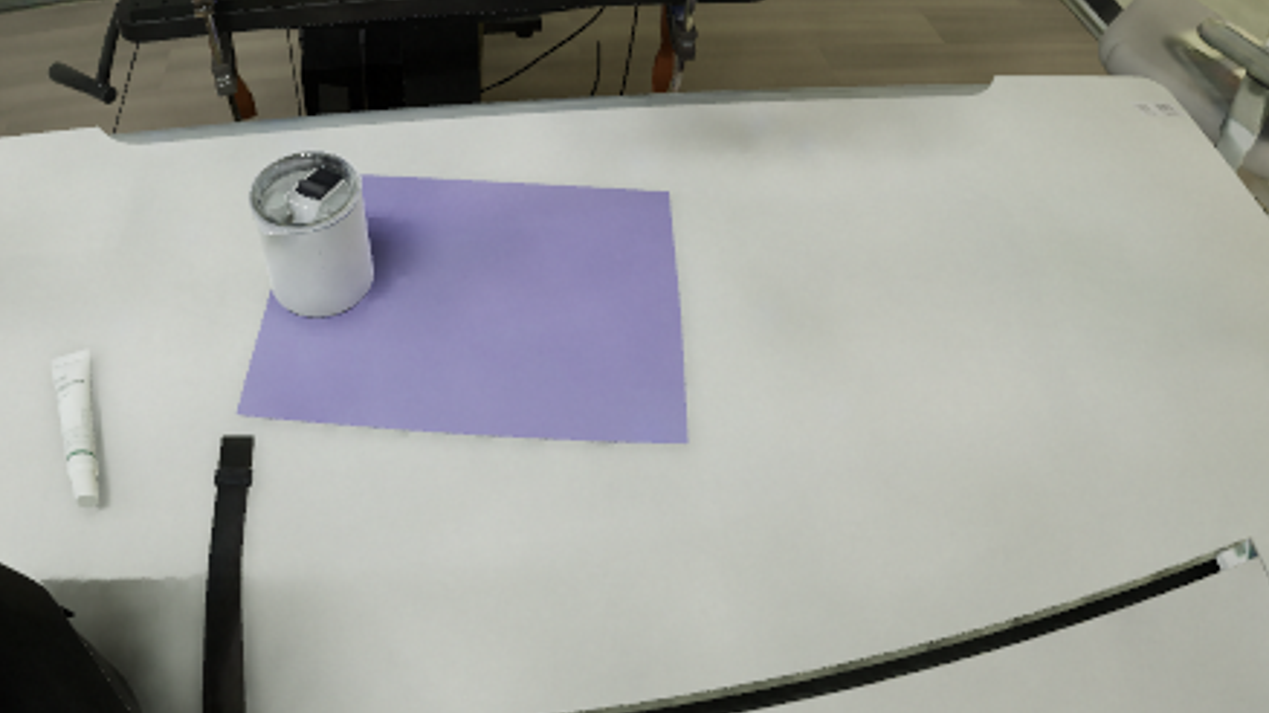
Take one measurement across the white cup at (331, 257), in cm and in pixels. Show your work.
Real span ≈ 8.0 cm
Edges: (269, 275), (370, 247)
Apparent span = √((370 − 269)² + (275 − 247)²) = 105 px
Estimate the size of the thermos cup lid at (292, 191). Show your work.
Real span ≈ 8.4 cm
Edges: (249, 197), (361, 183)
Apparent span = √((361 − 249)² + (197 − 183)²) = 113 px
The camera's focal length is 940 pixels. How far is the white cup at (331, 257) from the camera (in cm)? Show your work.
Depth = focal length × real span ÷ apparent span = 940 × 8.0 ÷ 105 = 71.6 cm
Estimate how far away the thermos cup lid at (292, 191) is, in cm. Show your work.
Depth = focal length × real span ÷ apparent span = 940 × 8.4 ÷ 113 = 69.9 cm
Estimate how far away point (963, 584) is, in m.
0.589
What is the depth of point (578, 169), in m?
0.857
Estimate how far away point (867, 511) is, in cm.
62.9
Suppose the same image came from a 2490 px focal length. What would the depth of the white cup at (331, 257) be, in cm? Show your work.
Depth = focal length × real span ÷ apparent span = 2490 × 8.0 ÷ 105 = 189.7 cm
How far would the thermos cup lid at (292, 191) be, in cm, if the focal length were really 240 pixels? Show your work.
Depth = focal length × real span ÷ apparent span = 240 × 8.4 ÷ 113 = 17.8 cm
